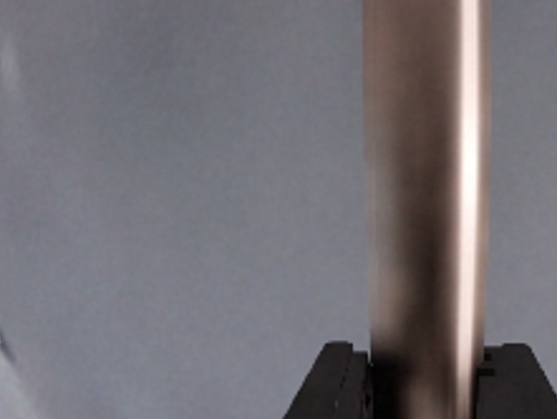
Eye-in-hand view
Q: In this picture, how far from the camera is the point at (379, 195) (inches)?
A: 2.1 in
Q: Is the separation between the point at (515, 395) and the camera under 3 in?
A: yep
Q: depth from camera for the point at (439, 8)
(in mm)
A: 48 mm
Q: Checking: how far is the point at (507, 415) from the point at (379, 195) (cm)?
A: 2.6 cm
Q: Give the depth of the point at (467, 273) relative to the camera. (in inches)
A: 2.1 in
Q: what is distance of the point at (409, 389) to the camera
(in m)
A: 0.056 m
